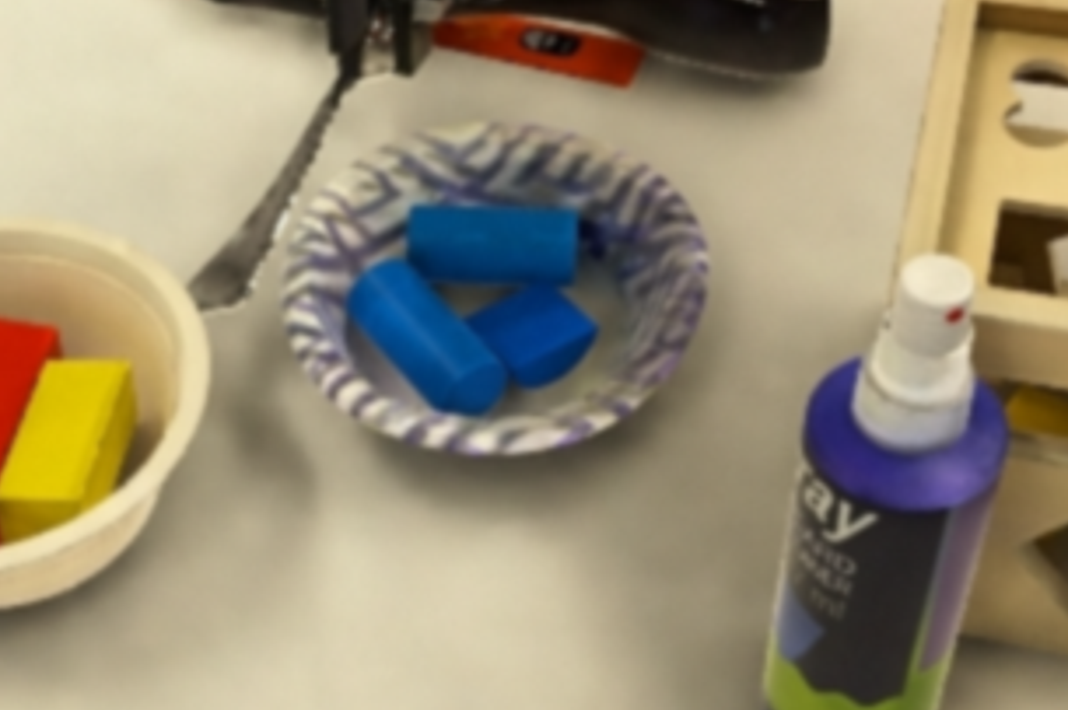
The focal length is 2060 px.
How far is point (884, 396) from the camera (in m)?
0.506
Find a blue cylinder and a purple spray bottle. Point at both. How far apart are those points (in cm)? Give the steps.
Blue cylinder: at (470, 368), depth: about 69.1 cm
Purple spray bottle: at (845, 564), depth: about 53.8 cm
Gap across the image: about 10.0 cm
Depth gap = 69.1 - 53.8 = 15.3 cm
Straight-line distance = sqrt(gap across the image^2 + depth gap^2) = sqrt(10.0^2 + 15.3^2) = 18.3 cm
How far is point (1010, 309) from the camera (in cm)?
53.9
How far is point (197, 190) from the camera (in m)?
0.805
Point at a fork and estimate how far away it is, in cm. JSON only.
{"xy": [246, 257], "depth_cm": 73.5}
